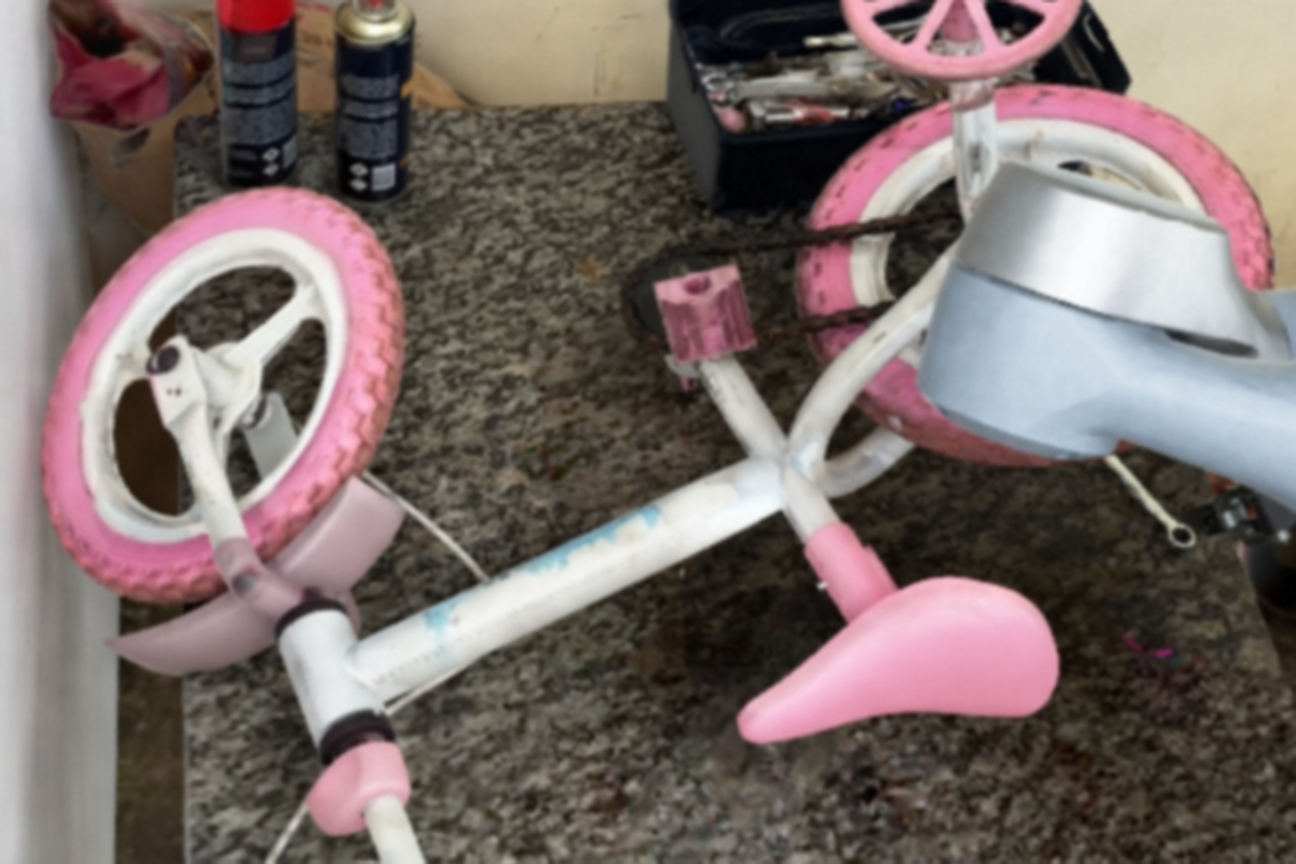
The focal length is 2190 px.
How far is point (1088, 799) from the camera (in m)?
1.298
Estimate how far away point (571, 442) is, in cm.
143.9
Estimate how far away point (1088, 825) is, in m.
1.287
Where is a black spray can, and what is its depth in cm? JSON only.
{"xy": [254, 151], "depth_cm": 151.4}
